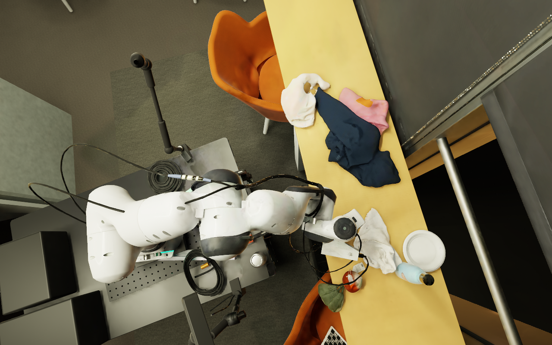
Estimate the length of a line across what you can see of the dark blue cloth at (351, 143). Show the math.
Real span: about 22.8 cm
Opposite edges: (338, 163), (367, 121)
Span in the image = sqrt((367 - 338)^2 + (163 - 121)^2) = 51 px
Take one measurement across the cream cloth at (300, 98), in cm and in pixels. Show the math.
Real span: about 26.3 cm
Opposite edges: (290, 123), (312, 73)
Span in the image = sqrt((312 - 290)^2 + (123 - 73)^2) = 55 px
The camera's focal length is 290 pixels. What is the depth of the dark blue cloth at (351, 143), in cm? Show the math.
Distance = focal length * real span / span in the image = 290 * 22.8 / 51 = 129.6 cm
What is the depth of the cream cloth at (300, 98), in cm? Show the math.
Distance = focal length * real span / span in the image = 290 * 26.3 / 55 = 138.7 cm
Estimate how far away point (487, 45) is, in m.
0.766
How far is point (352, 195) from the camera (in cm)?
130.7
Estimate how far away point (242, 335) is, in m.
1.906
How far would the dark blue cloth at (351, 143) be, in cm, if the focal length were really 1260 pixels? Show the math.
Distance = focal length * real span / span in the image = 1260 * 22.8 / 51 = 563.3 cm
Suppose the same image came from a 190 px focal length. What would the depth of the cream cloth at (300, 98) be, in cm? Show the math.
Distance = focal length * real span / span in the image = 190 * 26.3 / 55 = 90.9 cm
